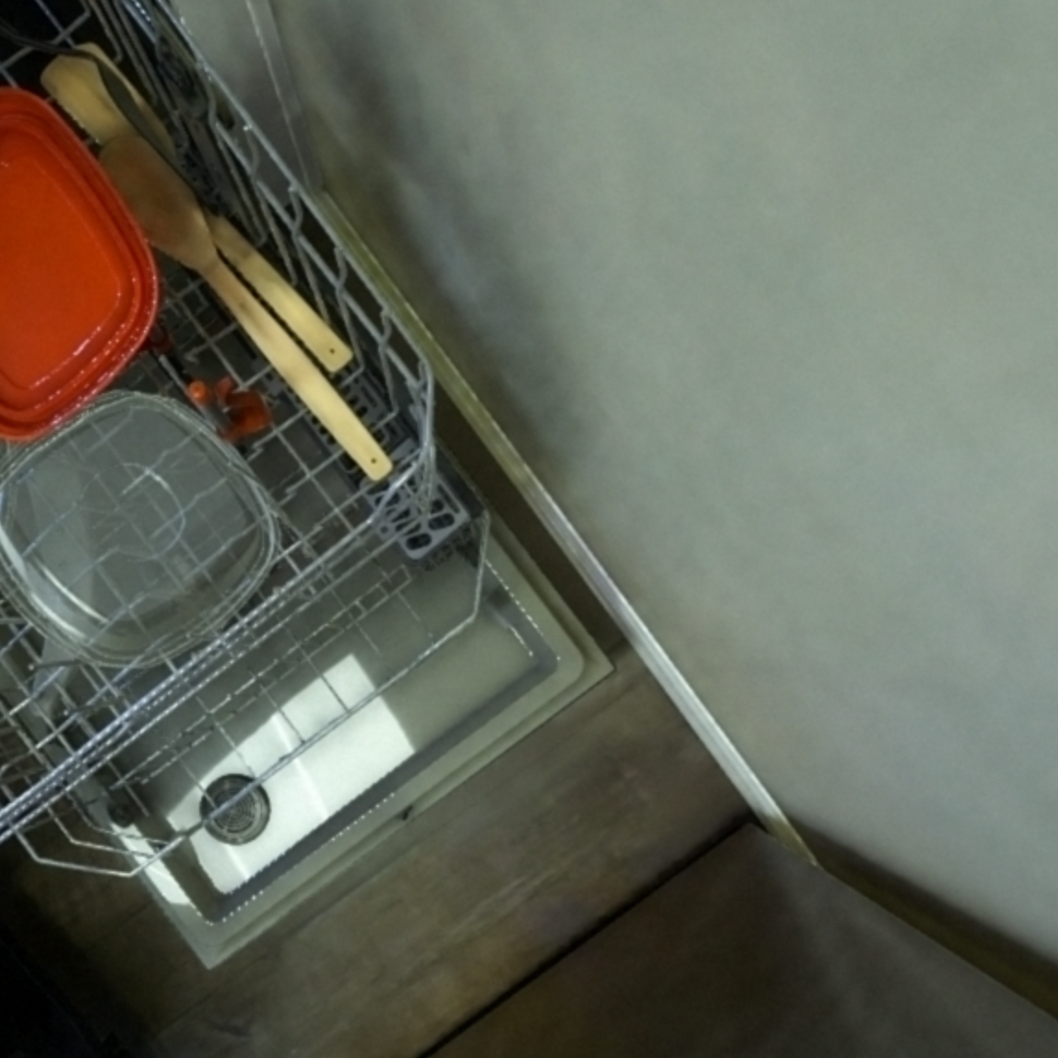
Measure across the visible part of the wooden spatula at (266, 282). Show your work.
Physical span ≈ 15.0 cm
Opposite edges: (203, 214), (345, 366)
Apparent span = √((345 - 203)² + (366 - 214)²) = 208 px
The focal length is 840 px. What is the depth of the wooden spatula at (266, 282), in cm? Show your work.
Depth = focal length · physical span / apparent span = 840 · 15.0 / 208 = 60.6 cm
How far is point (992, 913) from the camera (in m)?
0.633
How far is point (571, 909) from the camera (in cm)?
115.1
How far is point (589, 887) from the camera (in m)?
1.149
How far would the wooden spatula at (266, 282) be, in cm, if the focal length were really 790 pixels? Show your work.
Depth = focal length · physical span / apparent span = 790 · 15.0 / 208 = 57.0 cm
